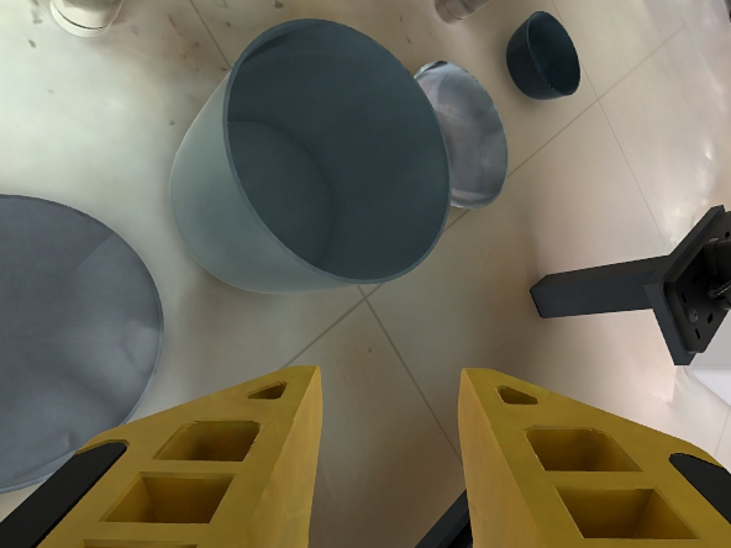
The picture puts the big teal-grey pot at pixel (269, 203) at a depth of 0.46 m.
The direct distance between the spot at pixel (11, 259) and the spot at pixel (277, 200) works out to 0.20 m.
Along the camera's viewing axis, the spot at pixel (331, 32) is 0.35 m out.
